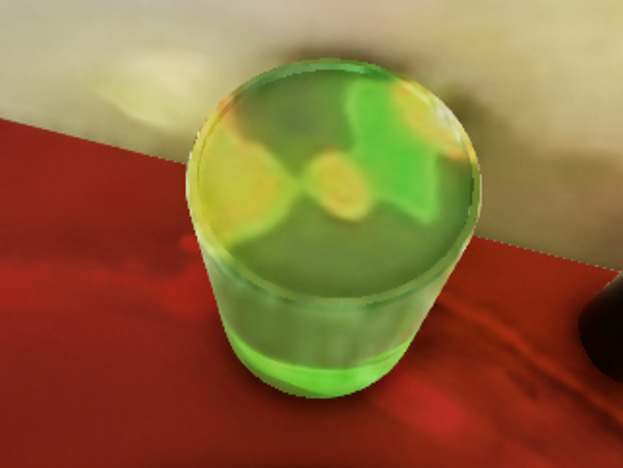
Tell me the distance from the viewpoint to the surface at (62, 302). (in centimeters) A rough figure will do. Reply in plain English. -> The camera sees the surface at (62, 302) at a depth of 25cm.
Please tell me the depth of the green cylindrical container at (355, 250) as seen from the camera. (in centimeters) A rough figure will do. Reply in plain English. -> The camera is separated from the green cylindrical container at (355, 250) by 15cm.
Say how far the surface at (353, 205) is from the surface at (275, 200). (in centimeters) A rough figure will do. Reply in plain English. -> Going straight from the surface at (353, 205) to the surface at (275, 200) covers 2cm.
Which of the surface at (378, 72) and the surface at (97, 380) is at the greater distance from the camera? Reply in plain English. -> From the camera's viewpoint, the farther of the surface at (378, 72) and the surface at (97, 380) is the surface at (97, 380).
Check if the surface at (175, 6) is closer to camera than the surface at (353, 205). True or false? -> false
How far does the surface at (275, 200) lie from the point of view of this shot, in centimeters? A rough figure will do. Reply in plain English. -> The surface at (275, 200) is at a depth of 16cm.
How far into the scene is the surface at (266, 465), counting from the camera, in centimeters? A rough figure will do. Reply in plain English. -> Relative to the camera, the surface at (266, 465) sits at a depth of 22cm.
